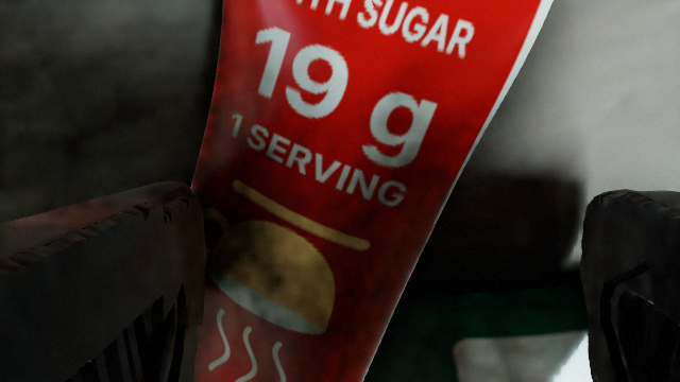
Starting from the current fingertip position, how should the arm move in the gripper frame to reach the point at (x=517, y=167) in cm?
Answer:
1.6 cm right, 0.5 cm up and 0.6 cm forward
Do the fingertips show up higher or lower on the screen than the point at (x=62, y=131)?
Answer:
lower
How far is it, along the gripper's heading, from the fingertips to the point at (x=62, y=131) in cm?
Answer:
about 1.0 cm
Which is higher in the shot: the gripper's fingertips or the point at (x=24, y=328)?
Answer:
the gripper's fingertips
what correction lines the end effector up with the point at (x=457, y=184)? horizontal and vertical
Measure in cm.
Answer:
0.9 cm right and 0.2 cm up
